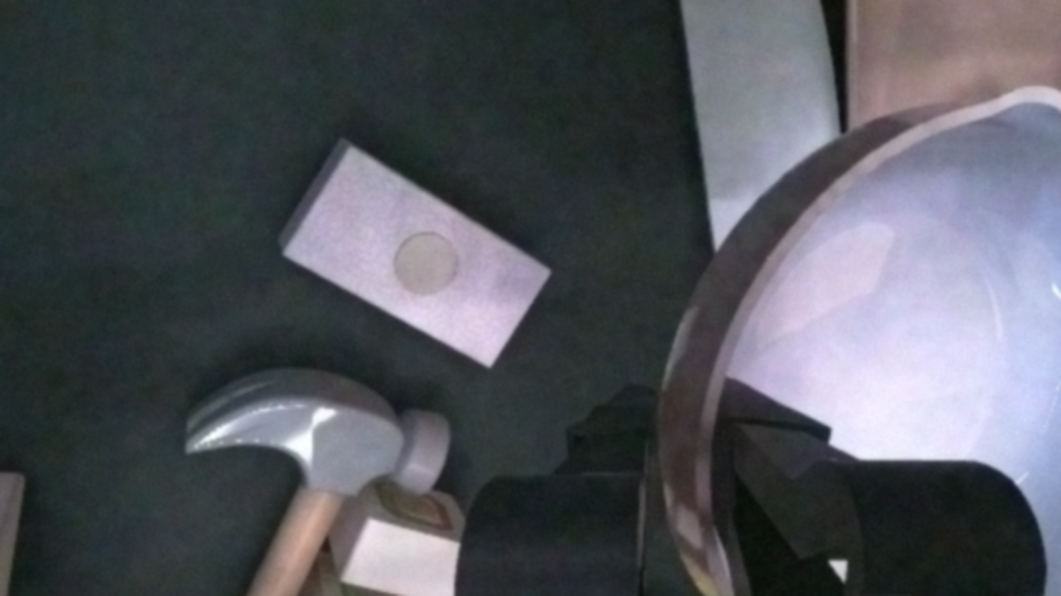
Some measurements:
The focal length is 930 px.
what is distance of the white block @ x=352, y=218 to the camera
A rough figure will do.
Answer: 26 cm
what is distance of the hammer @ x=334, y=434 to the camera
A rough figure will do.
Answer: 27 cm
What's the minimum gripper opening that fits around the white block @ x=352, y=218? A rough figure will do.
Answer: 4 cm
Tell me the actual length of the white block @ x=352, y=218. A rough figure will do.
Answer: 7 cm
